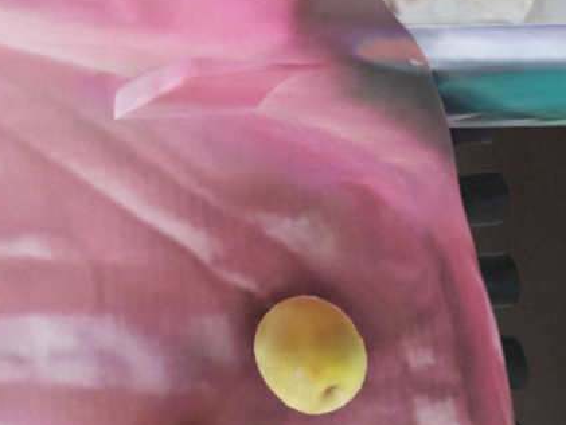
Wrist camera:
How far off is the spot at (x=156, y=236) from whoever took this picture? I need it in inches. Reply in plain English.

Looks like 8.5 in.

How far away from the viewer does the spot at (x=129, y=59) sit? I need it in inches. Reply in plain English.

About 6.5 in.

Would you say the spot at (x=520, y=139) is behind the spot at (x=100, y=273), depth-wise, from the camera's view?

yes

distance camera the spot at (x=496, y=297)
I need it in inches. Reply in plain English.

Estimated at 16.1 in.

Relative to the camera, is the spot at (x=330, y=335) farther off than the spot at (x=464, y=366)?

no

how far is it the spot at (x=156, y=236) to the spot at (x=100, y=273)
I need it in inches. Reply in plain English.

It's about 0.8 in.

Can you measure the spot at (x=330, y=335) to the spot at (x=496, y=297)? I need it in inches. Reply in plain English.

Roughly 9.2 in in a straight line.

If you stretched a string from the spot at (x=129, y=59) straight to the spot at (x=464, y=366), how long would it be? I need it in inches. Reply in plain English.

Best guess: 5.5 in.

